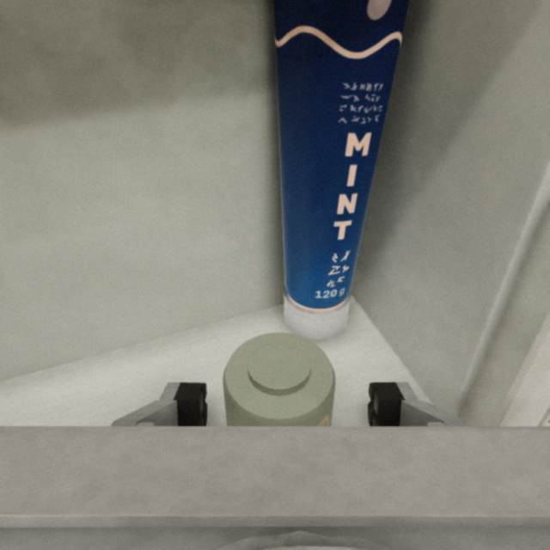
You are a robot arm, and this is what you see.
Compare the spot at pixel (229, 88) with the spot at pixel (541, 495): which one is closer to the camera? Return JSON. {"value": "spot at pixel (541, 495)"}
Is the spot at pixel (234, 478) less than 200 mm from the camera? Return JSON. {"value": true}
I'd like the distance from the camera to the spot at pixel (330, 290). Answer in mm. Return JSON. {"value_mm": 228}
From the camera, how far is the spot at pixel (473, 466)? Answer in mm. Return JSON. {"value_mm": 123}
Depth estimate for the spot at pixel (356, 436), please. Answer in mm. Return JSON. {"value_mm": 136}
In the actual world, the spot at pixel (473, 466) is how far from the spot at pixel (229, 88)? Answer in mm. Return JSON. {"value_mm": 150}
What's the depth of the spot at pixel (296, 189) in this frame? Answer in mm. Return JSON. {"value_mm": 203}
